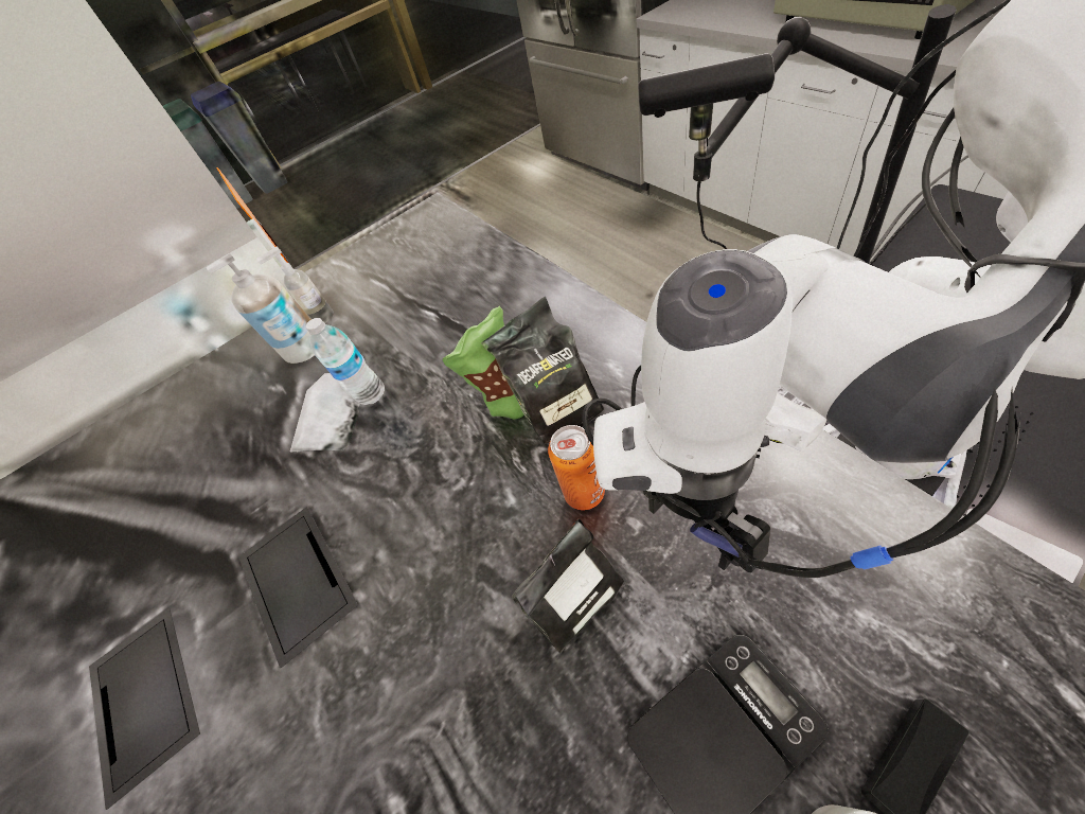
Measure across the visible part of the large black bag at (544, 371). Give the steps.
Actual span ≈ 13.1 cm
Edges: (512, 391), (578, 352)
Apparent span = √((578 - 512)² + (391 - 352)²) = 77 px
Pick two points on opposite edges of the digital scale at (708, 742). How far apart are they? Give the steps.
Actual span ≈ 19.3 cm
Edges: (662, 795), (790, 682)
Apparent span = √((790 - 662)² + (795 - 682)²) = 171 px
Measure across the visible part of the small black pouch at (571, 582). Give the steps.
Actual span ≈ 13.3 cm
Edges: (532, 622), (601, 552)
Apparent span = √((601 - 532)² + (622 - 552)²) = 98 px
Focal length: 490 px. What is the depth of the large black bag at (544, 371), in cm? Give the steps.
Depth = focal length · actual span / apparent span = 490 · 13.1 / 77 = 83.4 cm
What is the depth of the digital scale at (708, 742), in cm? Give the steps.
Depth = focal length · actual span / apparent span = 490 · 19.3 / 171 = 55.3 cm
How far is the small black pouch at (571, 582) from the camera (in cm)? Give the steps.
Depth = focal length · actual span / apparent span = 490 · 13.3 / 98 = 66.5 cm
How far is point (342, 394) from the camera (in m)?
1.00
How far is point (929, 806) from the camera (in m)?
0.48
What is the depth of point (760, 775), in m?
0.52
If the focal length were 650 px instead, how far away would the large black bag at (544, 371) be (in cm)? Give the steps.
Depth = focal length · actual span / apparent span = 650 · 13.1 / 77 = 110.6 cm
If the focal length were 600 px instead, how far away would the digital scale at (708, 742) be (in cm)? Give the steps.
Depth = focal length · actual span / apparent span = 600 · 19.3 / 171 = 67.7 cm
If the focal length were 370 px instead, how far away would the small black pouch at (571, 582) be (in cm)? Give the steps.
Depth = focal length · actual span / apparent span = 370 · 13.3 / 98 = 50.2 cm
